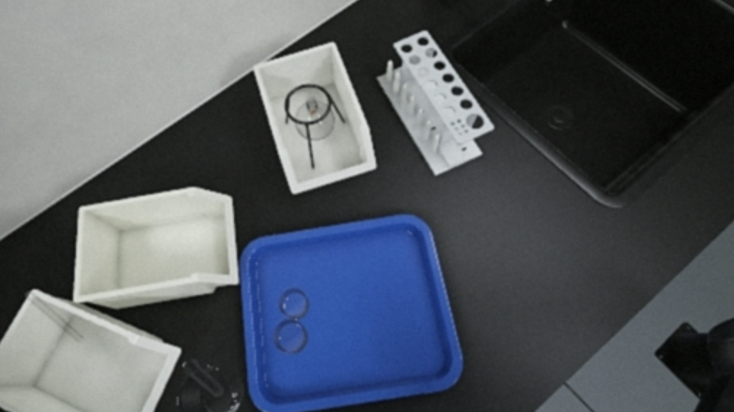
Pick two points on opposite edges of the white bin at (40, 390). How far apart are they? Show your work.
Real size: about 25.1 cm
Opposite edges: (1, 339), (154, 409)
Size in the image = sqrt((154 - 1)^2 + (409 - 339)^2) = 168 px
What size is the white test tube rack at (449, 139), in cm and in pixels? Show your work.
Real size: about 26.1 cm
Opposite edges: (396, 42), (470, 160)
Size in the image = sqrt((470 - 396)^2 + (160 - 42)^2) = 139 px
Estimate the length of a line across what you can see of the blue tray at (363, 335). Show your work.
Real size: about 33.5 cm
Opposite edges: (244, 329), (448, 298)
Size in the image = sqrt((448 - 244)^2 + (329 - 298)^2) = 206 px
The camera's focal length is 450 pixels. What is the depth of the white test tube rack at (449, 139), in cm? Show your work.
Depth = focal length * real size / size in the image = 450 * 26.1 / 139 = 84.5 cm
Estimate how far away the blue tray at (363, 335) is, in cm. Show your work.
Depth = focal length * real size / size in the image = 450 * 33.5 / 206 = 73.2 cm
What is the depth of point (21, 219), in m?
0.870
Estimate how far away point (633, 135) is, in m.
1.124
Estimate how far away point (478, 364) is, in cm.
71.8
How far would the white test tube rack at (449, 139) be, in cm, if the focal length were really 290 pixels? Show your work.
Depth = focal length * real size / size in the image = 290 * 26.1 / 139 = 54.5 cm
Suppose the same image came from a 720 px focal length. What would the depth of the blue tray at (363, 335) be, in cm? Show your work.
Depth = focal length * real size / size in the image = 720 * 33.5 / 206 = 117.1 cm
